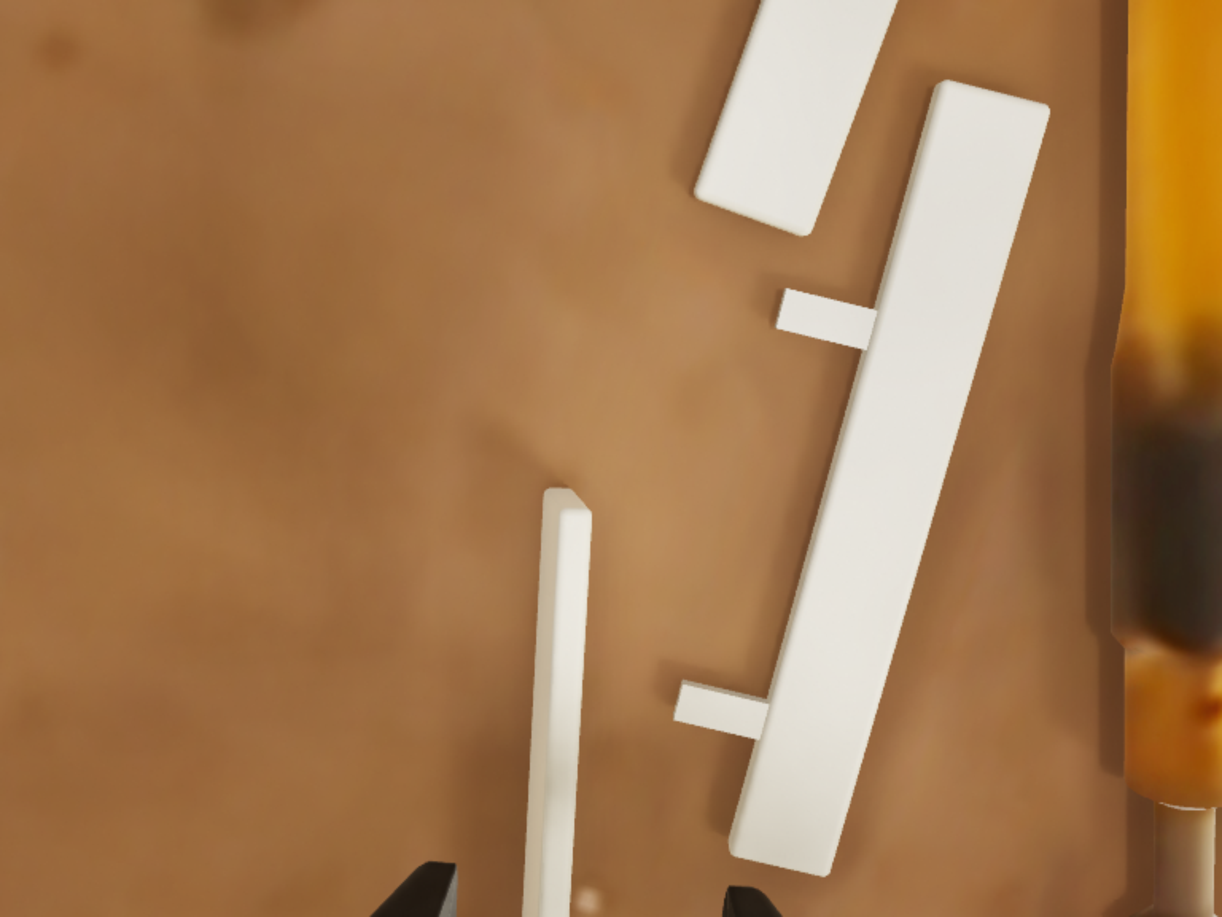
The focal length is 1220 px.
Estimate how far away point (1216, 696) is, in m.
0.124
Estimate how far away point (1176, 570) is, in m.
0.122
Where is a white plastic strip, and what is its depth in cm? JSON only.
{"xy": [565, 631], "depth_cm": 12.3}
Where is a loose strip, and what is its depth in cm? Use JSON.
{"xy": [772, 117], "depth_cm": 12.3}
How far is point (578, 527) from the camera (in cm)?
12.2
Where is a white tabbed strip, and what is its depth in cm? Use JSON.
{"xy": [996, 167], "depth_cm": 12.4}
